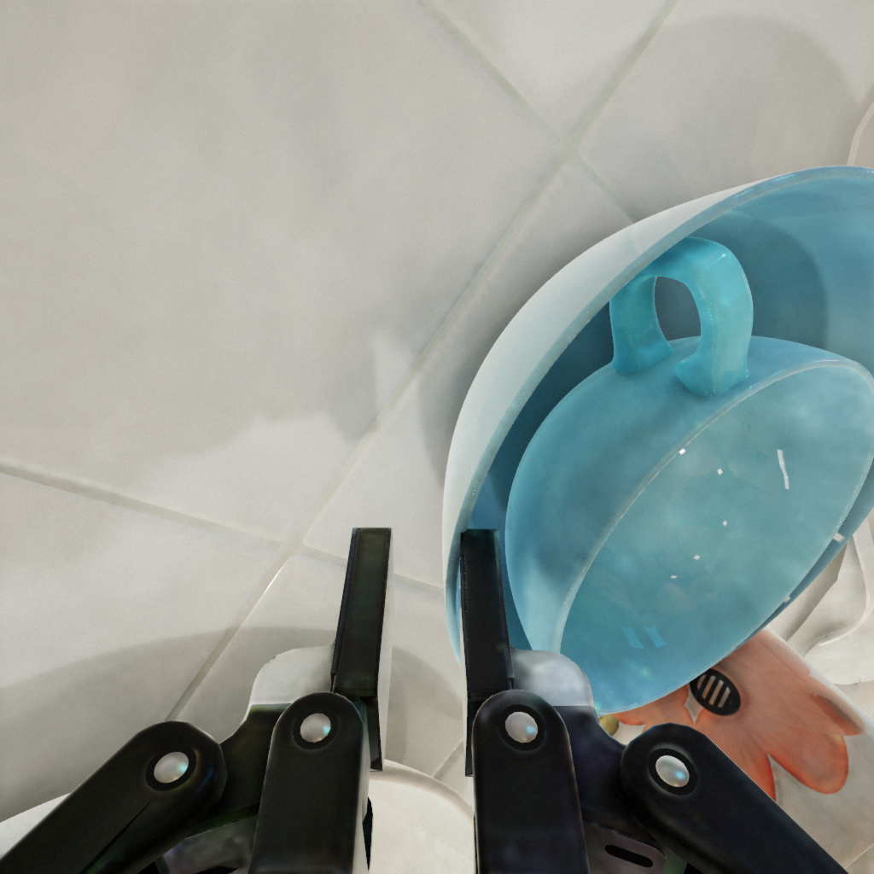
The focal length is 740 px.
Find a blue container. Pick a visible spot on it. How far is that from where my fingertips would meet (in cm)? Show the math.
Where the fingertips would meet: at (424, 568), depth ~ 14.3 cm
Blue container: at (721, 473), depth ~ 21.2 cm
Forward = object depth - fingertip depth = 21.2 - 14.3 = 6.9 cm
Right of the fingertips ~ 8.4 cm
Down from the fingertips ~ -1.5 cm
Total distance = sqrt(forward**2 + right**2 + down**2) = sqrt(6.9**2 + 8.4**2 + (-1.5)**2) = 11.0 cm
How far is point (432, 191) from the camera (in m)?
0.149
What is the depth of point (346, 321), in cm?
15.5
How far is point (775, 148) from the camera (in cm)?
18.7
